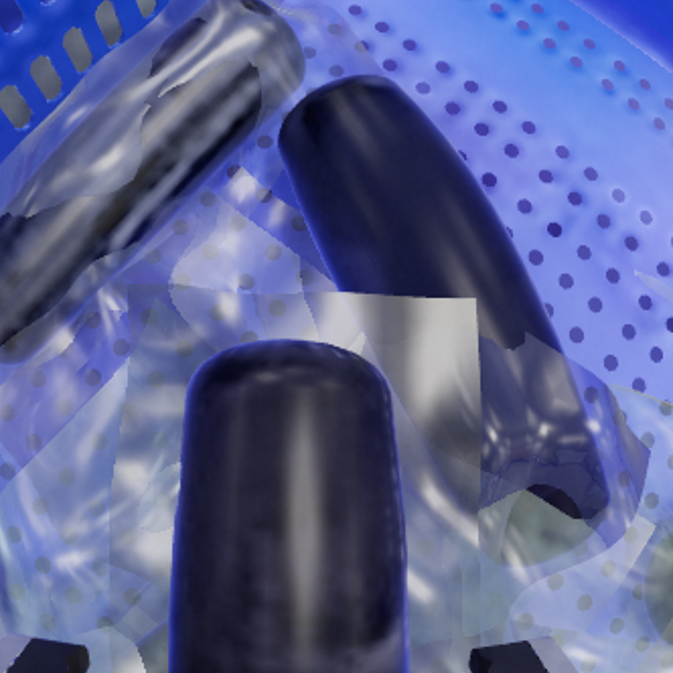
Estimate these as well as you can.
<question>hey which is further back, the black cylinder near (376, 189) or the blue crate near (566, 25)
A) the black cylinder
B) the blue crate</question>
<answer>B</answer>
<question>The surface at (319, 228) or the surface at (406, 661), farther from camera?
A) the surface at (319, 228)
B) the surface at (406, 661)</question>
<answer>A</answer>
<question>How far would I have to move to get from the blue crate near (566, 25) to the black cylinder near (376, 189) in a straight line?
A) 14.2 cm
B) 8.7 cm
C) 5.3 cm
D) 23.2 cm</question>
<answer>A</answer>
<question>please estimate depth for the surface at (221, 497)
A) 11.1 cm
B) 36.2 cm
C) 24.4 cm
D) 16.4 cm</question>
<answer>A</answer>
<question>Is the surface at (501, 305) farther from the camera than the surface at (112, 15)?
A) No
B) Yes</question>
<answer>A</answer>
<question>Between the surface at (112, 15) and the surface at (501, 305), how far is it?
A) 37.9 cm
B) 19.2 cm</question>
<answer>B</answer>
<question>How far away does the surface at (284, 420) sit from the point where this was shot?
A) 15.7 cm
B) 11.2 cm</question>
<answer>B</answer>
<question>How far off is the surface at (221, 497) from the surface at (319, 228)?
A) 8.6 cm
B) 4.7 cm
C) 2.6 cm
D) 15.6 cm</question>
<answer>A</answer>
